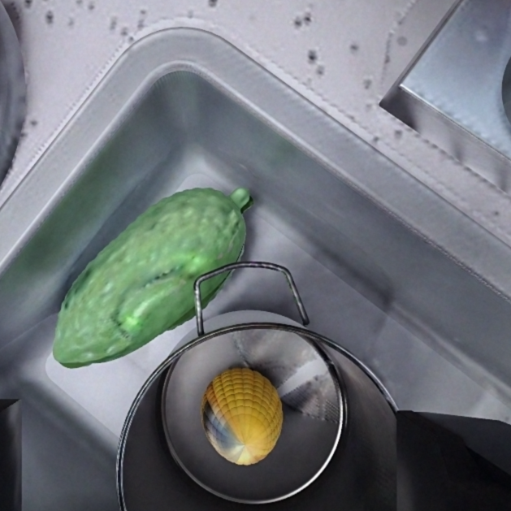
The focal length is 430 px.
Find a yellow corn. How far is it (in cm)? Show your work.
Location: (249, 396)
Edges: (241, 369), (241, 464)
Span in pixels = 464 − 369 = 95 px
Actual span ≈ 3.9 cm
Distance from the camera = focal length × actual span / span in pixels = 430 × 3.9 / 95 = 17.7 cm
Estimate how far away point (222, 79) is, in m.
0.149
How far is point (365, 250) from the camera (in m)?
0.182
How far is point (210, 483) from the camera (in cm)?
19.9
